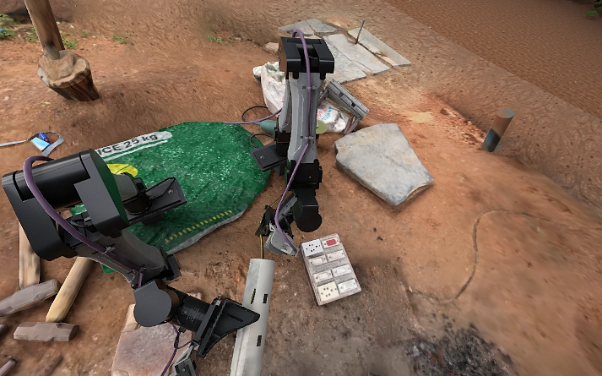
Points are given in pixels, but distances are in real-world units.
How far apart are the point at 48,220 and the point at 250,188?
0.597m

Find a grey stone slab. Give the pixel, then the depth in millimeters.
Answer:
[368, 149], 1023 millimeters

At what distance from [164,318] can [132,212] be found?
0.365 metres

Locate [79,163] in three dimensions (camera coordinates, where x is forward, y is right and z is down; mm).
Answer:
(290, -288, -32)

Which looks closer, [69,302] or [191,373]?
[191,373]

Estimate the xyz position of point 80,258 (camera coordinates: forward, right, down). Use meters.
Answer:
(0.592, -0.591, 0.190)

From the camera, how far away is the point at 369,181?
2.965ft

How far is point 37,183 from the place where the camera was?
0.887ft

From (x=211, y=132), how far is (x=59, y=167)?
720 mm

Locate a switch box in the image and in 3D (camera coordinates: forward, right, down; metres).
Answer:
(322, 274), at (0.686, 0.066, 0.260)

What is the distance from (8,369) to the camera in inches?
18.81

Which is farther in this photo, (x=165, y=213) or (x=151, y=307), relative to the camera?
(x=165, y=213)

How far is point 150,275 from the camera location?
0.426 m

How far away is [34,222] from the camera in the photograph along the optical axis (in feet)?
0.853

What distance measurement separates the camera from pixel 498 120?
104.9cm

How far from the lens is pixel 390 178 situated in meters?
0.929

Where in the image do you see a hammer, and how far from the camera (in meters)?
[65,333], 0.514 meters

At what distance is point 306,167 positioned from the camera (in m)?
0.513

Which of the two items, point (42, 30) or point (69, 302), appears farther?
point (42, 30)

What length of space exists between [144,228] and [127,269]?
0.371 m
